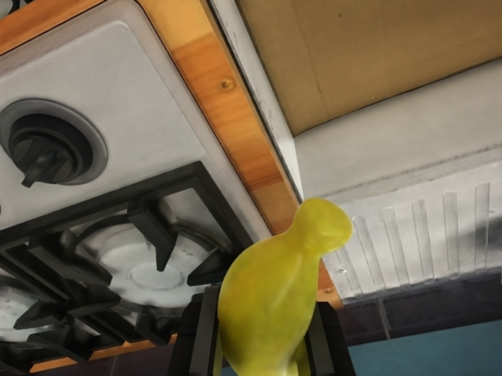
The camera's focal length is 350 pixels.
Operator: How much approach distance remains between the fingertips and the stove knob located at 45,162? A rough figure will do. Use a full sentence.
Robot: The gripper's remaining advance to be level with the stove knob located at 45,162 is 4 cm.
Operator: right of the claw: the stove knob located at 45,162?
Robot: No.
